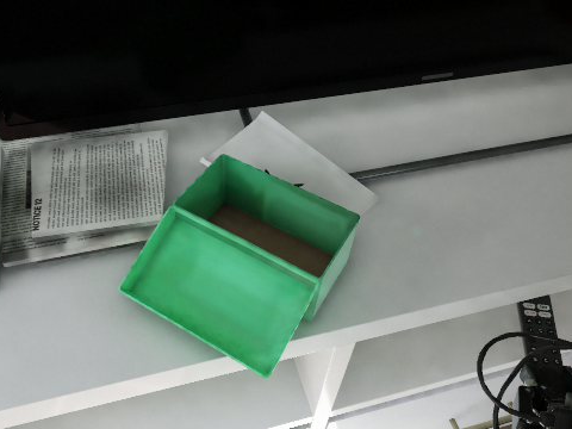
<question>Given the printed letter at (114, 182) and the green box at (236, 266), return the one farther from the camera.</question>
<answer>The printed letter is further.</answer>
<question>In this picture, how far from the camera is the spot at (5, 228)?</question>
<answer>Approximately 448mm.</answer>
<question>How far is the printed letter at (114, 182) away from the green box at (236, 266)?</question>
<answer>I get 164mm.</answer>
